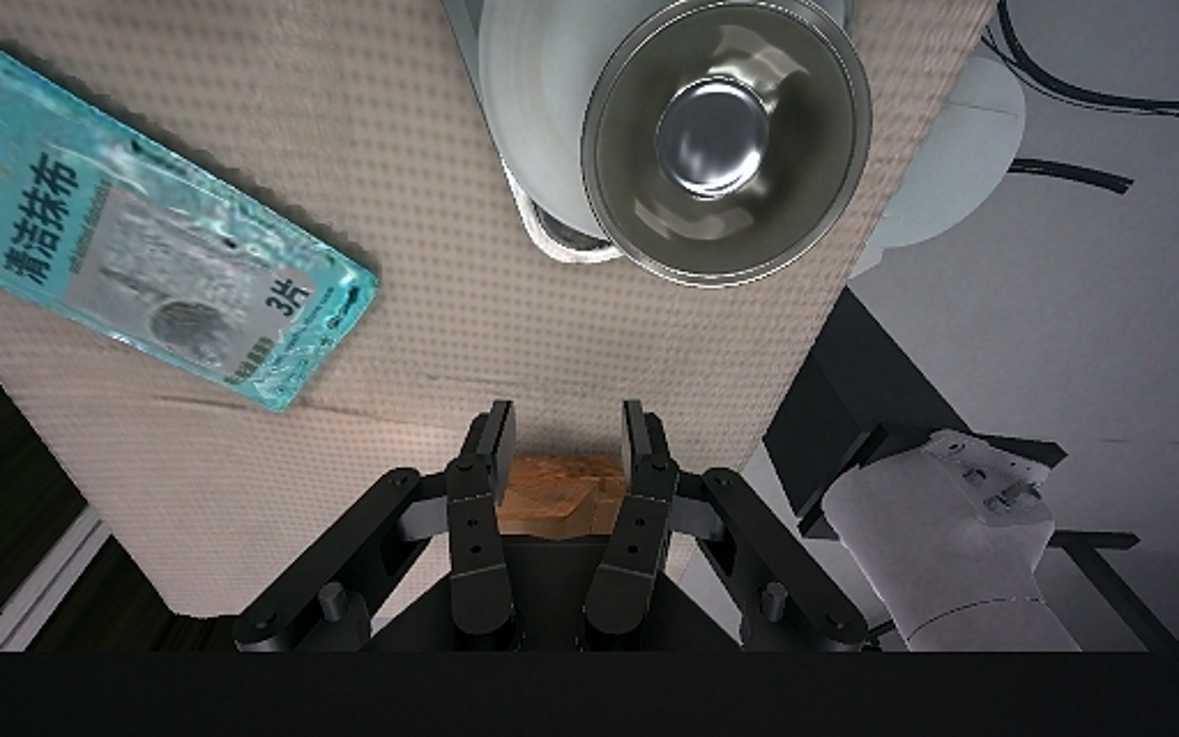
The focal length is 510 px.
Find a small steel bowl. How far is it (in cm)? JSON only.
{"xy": [763, 155], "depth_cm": 29.3}
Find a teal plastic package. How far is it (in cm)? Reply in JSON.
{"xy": [65, 247], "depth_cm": 30.0}
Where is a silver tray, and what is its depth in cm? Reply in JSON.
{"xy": [546, 226], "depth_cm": 31.6}
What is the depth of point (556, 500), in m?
0.435
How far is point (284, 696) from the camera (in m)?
0.031
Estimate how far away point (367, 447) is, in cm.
45.7
